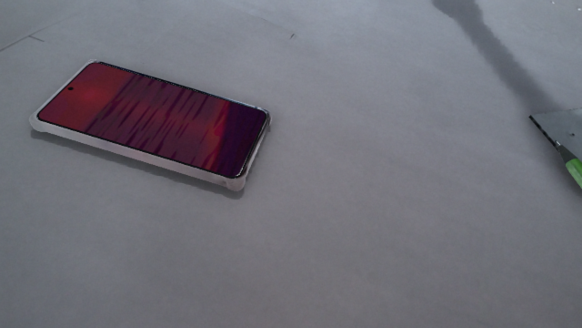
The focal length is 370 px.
Prompt: Please compare the green pencil at (567, 158) and the spot at (70, 135) and say which is nearer to the camera.
Response: I'd say the spot at (70, 135).

Prompt: The spot at (118, 73) is how far from the camera, in cm?
Response: The camera is 31.7 centimetres from the spot at (118, 73).

Prompt: Compute the depth of the spot at (221, 130) in camera coordinates. (in cm)
Response: Around 29.4 centimetres.

Prompt: what is distance of the smartphone at (115, 113) to the camera
(in cm)
Response: Roughly 29.0 centimetres.

Prompt: What's the as-the-crow-flies distance from the smartphone at (115, 113) to the green pencil at (567, 158), in cm?
Response: ~39.1 centimetres

